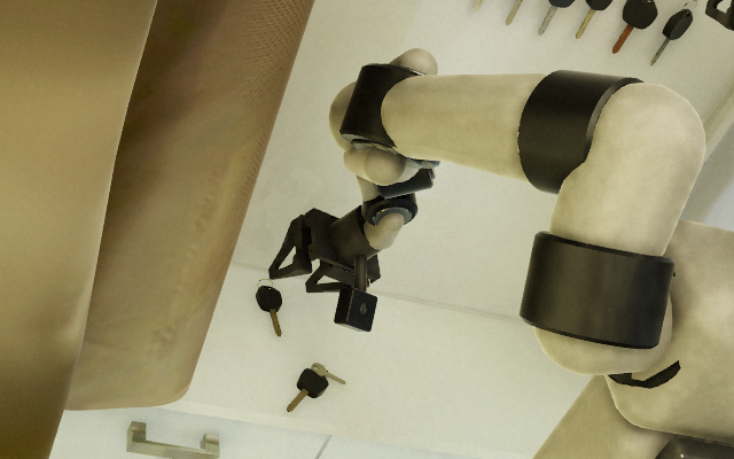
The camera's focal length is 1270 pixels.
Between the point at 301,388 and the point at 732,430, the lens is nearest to the point at 732,430.
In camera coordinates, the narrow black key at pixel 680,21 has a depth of 140.4 cm.
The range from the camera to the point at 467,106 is 92.2 cm.
